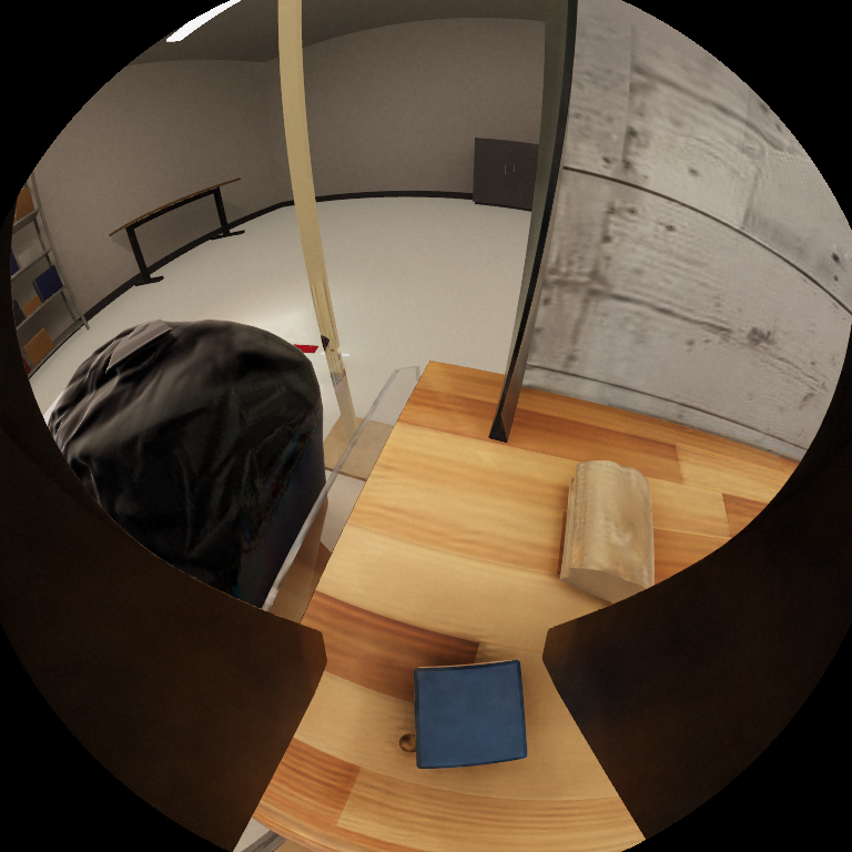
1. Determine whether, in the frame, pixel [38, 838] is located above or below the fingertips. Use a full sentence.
In the frame, pixel [38, 838] is below the fingertips.
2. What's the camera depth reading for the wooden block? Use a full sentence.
The distance between the lens and the wooden block is 8.9 cm.
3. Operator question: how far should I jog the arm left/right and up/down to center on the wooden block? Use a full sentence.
To face the wooden block head-on, the hand should translate 5.6 cm to the right and 1.5 cm up.
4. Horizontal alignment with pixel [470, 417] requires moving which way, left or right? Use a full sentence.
To line up with pixel [470, 417], the gripper must shift right.
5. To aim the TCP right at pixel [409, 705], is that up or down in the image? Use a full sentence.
For pointing at pixel [409, 705], the required shift in the wrist image is down.
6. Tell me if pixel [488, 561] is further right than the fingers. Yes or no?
yes
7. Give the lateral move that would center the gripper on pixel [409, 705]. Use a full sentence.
The side-to-side move that centers the gripper on pixel [409, 705] is 0.8 cm to the left.
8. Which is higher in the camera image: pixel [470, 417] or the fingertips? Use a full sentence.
In the camera image, pixel [470, 417] appears higher than the fingertips.
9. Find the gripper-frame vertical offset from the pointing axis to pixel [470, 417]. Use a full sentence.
Looking through the wrist camera, the vertical separation between the gripper's forward line and pixel [470, 417] is 6.2 cm up.
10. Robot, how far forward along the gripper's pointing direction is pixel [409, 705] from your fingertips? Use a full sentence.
Moving straight along its axis, the tool tip reaches the level of pixel [409, 705] after 0.9 cm.
